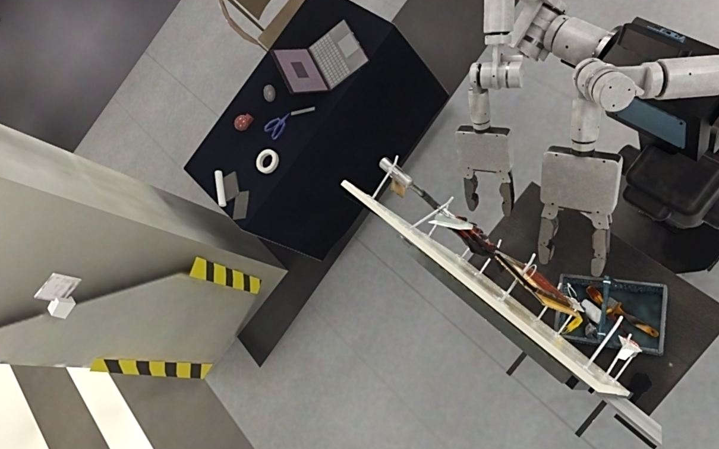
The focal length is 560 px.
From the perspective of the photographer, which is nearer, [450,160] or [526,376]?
[526,376]

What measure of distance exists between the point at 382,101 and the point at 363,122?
0.14 meters

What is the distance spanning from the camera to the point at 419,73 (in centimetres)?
284.3

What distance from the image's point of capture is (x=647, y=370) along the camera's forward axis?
171.7cm

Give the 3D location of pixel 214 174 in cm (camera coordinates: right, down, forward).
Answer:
(-72.5, -25.2, 283.1)

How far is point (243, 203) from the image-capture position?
2678 millimetres

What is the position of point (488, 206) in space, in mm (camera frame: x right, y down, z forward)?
(692, -94, 3005)

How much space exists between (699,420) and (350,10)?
7.788ft

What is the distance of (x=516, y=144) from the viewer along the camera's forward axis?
3.02m

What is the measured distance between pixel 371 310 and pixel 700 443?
1647 millimetres

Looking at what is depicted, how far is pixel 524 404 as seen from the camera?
104.85 inches

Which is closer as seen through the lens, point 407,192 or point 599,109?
point 599,109

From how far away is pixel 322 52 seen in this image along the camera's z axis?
8.799ft

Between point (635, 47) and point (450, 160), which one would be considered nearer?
point (635, 47)

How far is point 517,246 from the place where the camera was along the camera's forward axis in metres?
2.01

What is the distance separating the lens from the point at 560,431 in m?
2.56

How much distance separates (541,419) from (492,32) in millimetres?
1917

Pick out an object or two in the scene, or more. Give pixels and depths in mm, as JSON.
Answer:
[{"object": "hacksaw", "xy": [538, 290], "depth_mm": 976}, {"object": "hammer", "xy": [404, 180], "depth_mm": 1158}]
